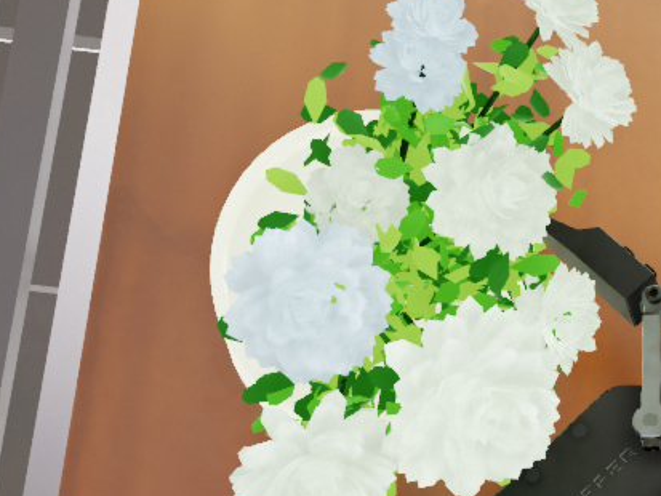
The range from the camera to the spot at pixel (x=383, y=74) is 0.54 metres.
The spot at pixel (x=460, y=424) has a depth from the camera of 0.50 metres.
Taking depth into account, the spot at pixel (x=519, y=199) and the spot at pixel (x=383, y=74) are 0.06 metres apart.
Seen from the camera, the spot at pixel (x=440, y=5) lies at a depth of 0.52 metres.
As the crow flies, the spot at pixel (x=604, y=428) to the spot at pixel (x=440, y=5) is 0.14 metres.
Seen from the camera, the spot at pixel (x=652, y=362) lies at a depth of 0.56 metres.
